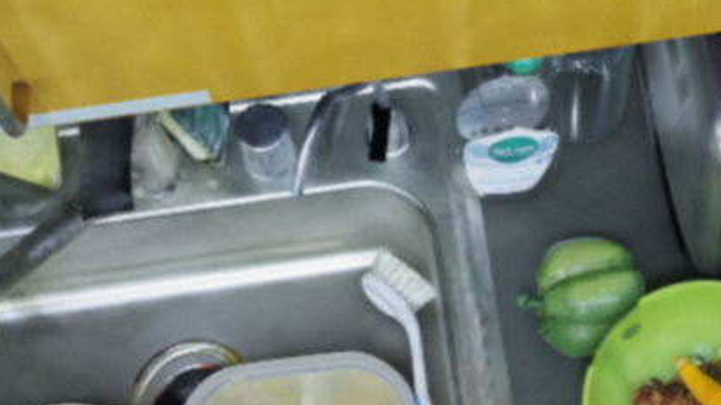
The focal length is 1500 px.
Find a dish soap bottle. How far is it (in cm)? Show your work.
Pixel: (506, 108)
Opposite edges: (449, 128), (564, 128)
Span in the image = 564 - 449 = 115 px
True span ≈ 8.7 cm
Distance from the camera = focal length · true span / span in the image = 1500 · 8.7 / 115 = 113.5 cm
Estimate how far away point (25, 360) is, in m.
1.32
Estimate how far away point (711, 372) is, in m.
1.12
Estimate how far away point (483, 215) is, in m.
1.22
